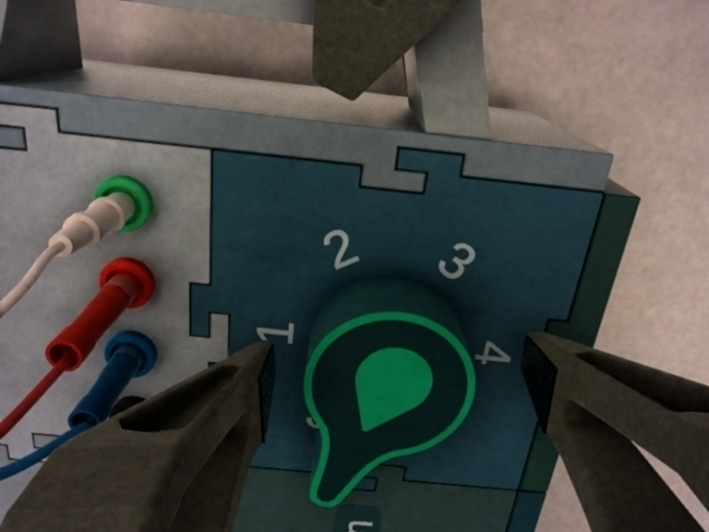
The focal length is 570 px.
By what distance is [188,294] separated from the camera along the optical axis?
15.7cm

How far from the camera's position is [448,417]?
0.480 feet

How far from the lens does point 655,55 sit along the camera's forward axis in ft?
0.684

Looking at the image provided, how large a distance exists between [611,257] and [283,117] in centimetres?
9.3

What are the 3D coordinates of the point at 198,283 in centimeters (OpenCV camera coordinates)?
(-4.3, 0.5, 15.7)

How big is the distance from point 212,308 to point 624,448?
10.8cm

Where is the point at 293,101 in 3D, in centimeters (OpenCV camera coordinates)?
(-1.8, -4.8, 16.6)

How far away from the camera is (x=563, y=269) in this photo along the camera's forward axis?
154 mm

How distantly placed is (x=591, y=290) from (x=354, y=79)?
0.281 feet

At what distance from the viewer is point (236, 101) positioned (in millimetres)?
154

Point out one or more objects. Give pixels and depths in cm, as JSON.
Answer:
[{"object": "blue plug", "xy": [99, 394], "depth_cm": 14.0}, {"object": "white plug", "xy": [111, 209], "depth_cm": 13.1}, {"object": "red plug", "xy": [103, 310], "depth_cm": 13.4}, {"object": "red wire", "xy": [54, 373], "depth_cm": 11.6}]

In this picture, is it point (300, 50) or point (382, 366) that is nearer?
point (382, 366)

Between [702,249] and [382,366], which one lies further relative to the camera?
[702,249]

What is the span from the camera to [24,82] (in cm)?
14.2

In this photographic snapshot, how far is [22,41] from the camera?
141mm

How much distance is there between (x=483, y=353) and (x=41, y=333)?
12.7 centimetres

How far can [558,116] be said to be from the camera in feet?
0.712
